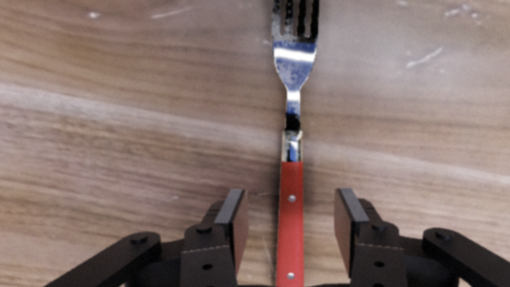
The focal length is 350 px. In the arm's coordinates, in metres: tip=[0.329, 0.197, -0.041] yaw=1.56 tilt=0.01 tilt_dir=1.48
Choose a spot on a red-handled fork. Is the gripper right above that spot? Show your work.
Red-handled fork: pixel (298, 64)
Where the gripper would land: (290, 181)
Offset right in the picture: about 0.005 m
Offset up in the picture: about 0.063 m
Picture right, in the arm's axes = (cos(yaw), sin(yaw)) = (cos(1.56), sin(1.56)) = (0.011, 1.000)
Picture up, in the arm's axes = (-sin(yaw), cos(yaw)) = (-1.000, 0.011)
Move = offset right * picture right + offset up * picture up = 0.005 * (0.011, 1.000) + 0.063 * (-1.000, 0.011) = (-0.063, 0.006) m
New position = tip + move = (0.329, 0.197) + (-0.063, 0.006) = (0.266, 0.203) m
Length of the move = sqrt((-0.063)^2 + 0.006^2) = 0.063 m
Lined up (within 0.02 m)? 0.063 >= 0.02, so no
